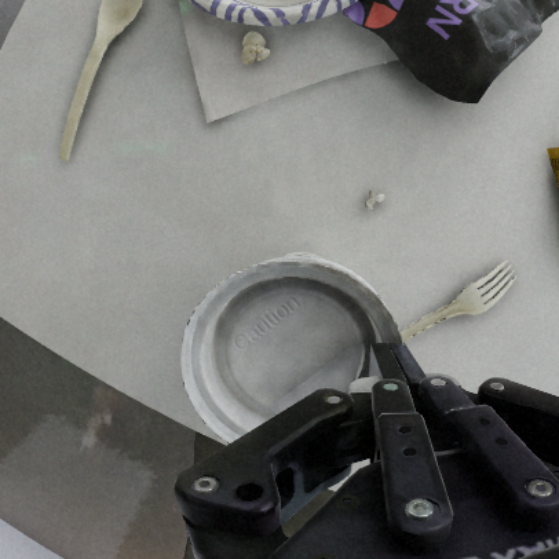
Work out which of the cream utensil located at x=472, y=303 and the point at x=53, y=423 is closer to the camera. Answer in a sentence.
From the camera's viewpoint, the closer of the cream utensil located at x=472, y=303 and the point at x=53, y=423 is the cream utensil located at x=472, y=303.
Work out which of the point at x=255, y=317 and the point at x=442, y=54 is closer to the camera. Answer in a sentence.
From the camera's viewpoint, the closer of the point at x=255, y=317 and the point at x=442, y=54 is the point at x=255, y=317.
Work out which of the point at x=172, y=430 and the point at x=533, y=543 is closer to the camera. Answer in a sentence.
From the camera's viewpoint, the closer of the point at x=172, y=430 and the point at x=533, y=543 is the point at x=533, y=543.
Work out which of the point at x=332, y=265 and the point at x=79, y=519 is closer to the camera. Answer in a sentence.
From the camera's viewpoint, the closer of the point at x=332, y=265 and the point at x=79, y=519 is the point at x=332, y=265.
